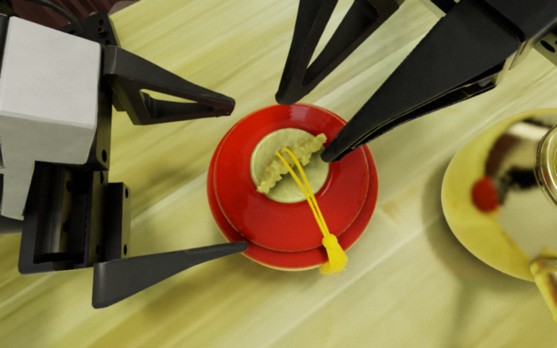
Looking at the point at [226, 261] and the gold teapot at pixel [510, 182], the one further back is the point at [226, 261].
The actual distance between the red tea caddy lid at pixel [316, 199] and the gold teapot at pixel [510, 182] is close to 13 centimeters.
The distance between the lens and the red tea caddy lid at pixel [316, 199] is 16 centimeters.
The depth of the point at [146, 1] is 38 centimeters.
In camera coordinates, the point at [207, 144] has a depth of 31 centimeters.
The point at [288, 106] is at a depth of 19 centimeters.
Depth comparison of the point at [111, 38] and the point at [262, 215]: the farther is the point at [111, 38].
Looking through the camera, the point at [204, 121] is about 31 centimeters away.
